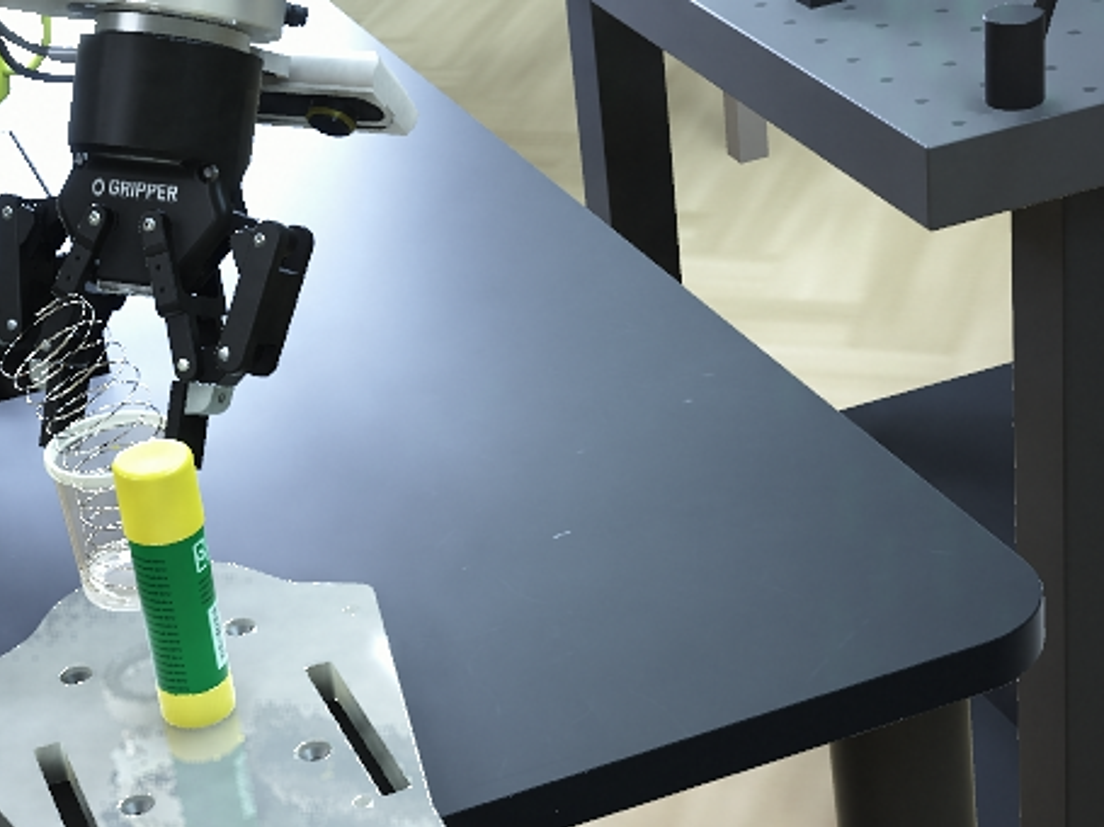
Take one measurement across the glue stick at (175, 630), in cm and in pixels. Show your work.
True size ≈ 2.8 cm
Endpoints: (148, 636), (220, 622)
Size in the image = sqrt((220 - 148)^2 + (636 - 622)^2) = 73 px
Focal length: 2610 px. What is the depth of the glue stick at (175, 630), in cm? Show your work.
Depth = focal length * true size / size in the image = 2610 * 2.8 / 73 = 100.1 cm
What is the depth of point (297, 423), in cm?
128.1
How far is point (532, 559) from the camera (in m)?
1.14
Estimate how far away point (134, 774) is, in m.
1.00
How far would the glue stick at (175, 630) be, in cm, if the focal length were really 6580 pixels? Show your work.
Depth = focal length * true size / size in the image = 6580 * 2.8 / 73 = 252.4 cm
